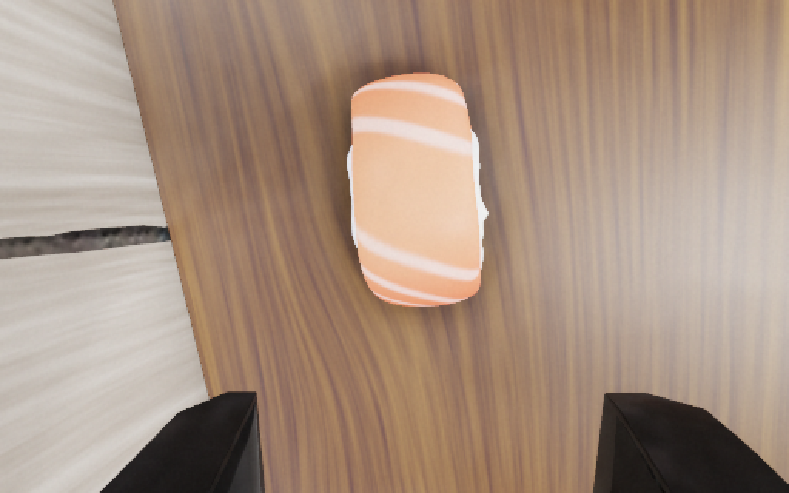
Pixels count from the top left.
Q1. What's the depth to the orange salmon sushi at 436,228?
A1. around 6.0 in

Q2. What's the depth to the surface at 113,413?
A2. around 5.9 in

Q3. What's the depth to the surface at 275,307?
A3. around 7.4 in

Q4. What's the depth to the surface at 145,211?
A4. around 6.8 in

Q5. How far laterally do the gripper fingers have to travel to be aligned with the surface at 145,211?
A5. left 2.9 in

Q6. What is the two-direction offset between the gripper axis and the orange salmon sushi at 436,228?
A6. right 0.2 in and up 0.9 in

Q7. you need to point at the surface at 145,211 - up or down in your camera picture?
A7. up

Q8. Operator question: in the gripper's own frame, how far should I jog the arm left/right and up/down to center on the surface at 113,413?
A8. left 2.8 in and down 0.7 in

